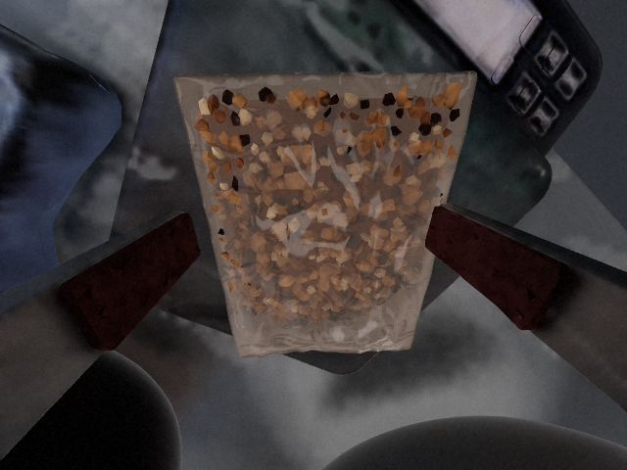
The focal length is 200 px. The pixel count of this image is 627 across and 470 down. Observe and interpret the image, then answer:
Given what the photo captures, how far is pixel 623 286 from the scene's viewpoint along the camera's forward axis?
0.03 metres

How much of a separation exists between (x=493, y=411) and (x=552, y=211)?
0.30 meters

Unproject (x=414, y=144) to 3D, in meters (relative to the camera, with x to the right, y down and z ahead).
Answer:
(0.035, -0.031, 0.070)

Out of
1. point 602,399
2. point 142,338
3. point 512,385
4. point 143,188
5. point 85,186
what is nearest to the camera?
point 143,188

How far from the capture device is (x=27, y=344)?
0.03 metres

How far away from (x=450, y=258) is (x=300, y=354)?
12.0 cm

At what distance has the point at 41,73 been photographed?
87 millimetres

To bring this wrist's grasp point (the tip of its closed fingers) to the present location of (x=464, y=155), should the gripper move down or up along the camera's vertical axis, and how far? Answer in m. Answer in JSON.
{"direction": "up", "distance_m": 0.034}

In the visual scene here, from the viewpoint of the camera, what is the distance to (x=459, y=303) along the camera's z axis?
196 mm

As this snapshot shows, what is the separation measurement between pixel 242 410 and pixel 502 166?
0.35m

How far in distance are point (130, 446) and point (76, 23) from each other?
0.832 feet

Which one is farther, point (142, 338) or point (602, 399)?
point (602, 399)

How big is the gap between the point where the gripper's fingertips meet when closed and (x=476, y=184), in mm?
84

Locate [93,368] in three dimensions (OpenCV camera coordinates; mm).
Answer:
(-161, 98, 150)

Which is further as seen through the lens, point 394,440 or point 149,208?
point 394,440

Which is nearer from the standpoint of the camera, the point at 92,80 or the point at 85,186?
the point at 92,80

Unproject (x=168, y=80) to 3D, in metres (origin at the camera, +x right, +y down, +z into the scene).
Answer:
(-0.055, -0.058, 0.077)

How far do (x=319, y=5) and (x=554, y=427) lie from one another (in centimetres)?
39.6

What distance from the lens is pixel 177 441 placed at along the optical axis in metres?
0.18

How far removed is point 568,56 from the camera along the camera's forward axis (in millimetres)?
99

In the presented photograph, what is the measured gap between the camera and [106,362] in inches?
6.33

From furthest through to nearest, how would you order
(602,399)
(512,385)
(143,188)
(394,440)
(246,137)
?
1. (602,399)
2. (512,385)
3. (394,440)
4. (143,188)
5. (246,137)

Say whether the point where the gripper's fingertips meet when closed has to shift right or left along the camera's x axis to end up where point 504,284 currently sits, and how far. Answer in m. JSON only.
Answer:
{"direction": "right", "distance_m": 0.044}

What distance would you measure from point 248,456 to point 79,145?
1.419ft

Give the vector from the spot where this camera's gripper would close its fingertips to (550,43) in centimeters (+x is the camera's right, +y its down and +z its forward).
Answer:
(11.3, -9.0, 2.2)

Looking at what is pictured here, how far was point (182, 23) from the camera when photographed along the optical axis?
71 millimetres

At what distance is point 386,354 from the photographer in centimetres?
22.3
